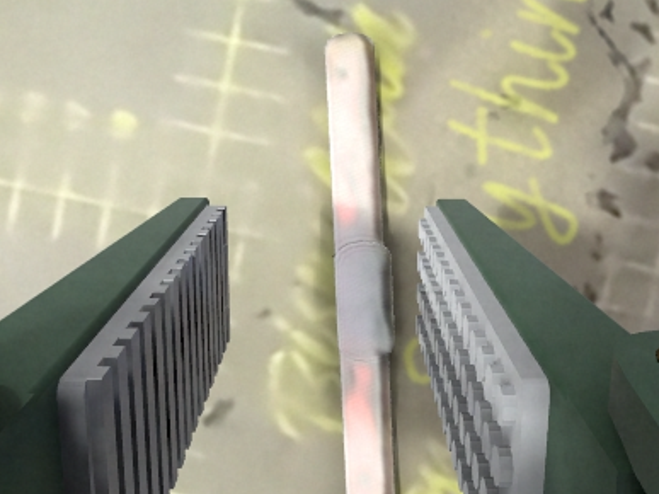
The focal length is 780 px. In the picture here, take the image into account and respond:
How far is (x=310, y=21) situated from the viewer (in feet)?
0.574

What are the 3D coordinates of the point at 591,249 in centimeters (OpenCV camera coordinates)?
(6.0, 0.1, 17.7)

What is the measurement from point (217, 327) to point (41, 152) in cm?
8.8

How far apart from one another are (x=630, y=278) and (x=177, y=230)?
0.383 feet

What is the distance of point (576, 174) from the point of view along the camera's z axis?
0.176m

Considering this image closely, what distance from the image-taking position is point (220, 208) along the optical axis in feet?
0.391

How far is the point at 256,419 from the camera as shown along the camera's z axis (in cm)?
18.1

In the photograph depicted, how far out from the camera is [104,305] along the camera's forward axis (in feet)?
0.233

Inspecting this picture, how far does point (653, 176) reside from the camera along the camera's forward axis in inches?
6.90

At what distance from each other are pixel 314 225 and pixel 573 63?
0.069 metres

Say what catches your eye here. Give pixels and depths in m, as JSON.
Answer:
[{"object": "wooden stick", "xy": [358, 198], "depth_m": 0.174}]

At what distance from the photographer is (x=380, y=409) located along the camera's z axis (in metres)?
0.177

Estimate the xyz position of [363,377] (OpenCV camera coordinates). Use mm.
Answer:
(8, 29, 177)

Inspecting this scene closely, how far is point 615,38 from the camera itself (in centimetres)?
17.3

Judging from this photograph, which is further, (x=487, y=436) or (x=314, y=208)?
(x=314, y=208)

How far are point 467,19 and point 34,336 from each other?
136mm
